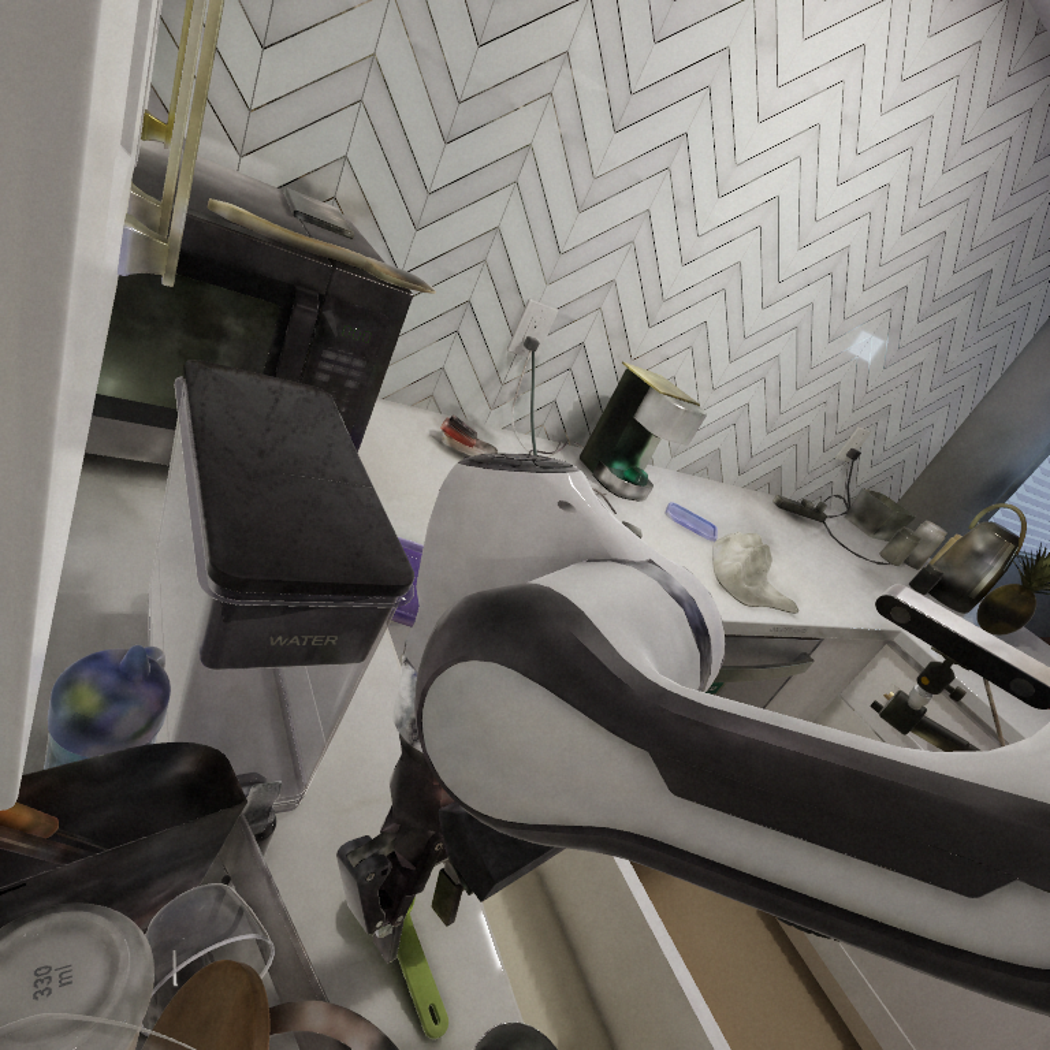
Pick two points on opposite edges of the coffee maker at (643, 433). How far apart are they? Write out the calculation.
Physical size ≈ 25.3 cm
Opposite edges: (612, 493), (664, 395)
Size in the image = √((664 − 612)² + (493 − 395)²) = 111 px
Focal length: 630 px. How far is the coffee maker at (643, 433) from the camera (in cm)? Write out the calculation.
Distance = focal length × physical size ÷ size in the image = 630 × 25.3 ÷ 111 = 143.6 cm
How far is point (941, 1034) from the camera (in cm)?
141.4
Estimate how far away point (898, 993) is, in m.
1.492
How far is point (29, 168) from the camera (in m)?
0.063
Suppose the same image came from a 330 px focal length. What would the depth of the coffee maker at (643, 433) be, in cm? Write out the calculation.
Distance = focal length × physical size ÷ size in the image = 330 × 25.3 ÷ 111 = 75.2 cm
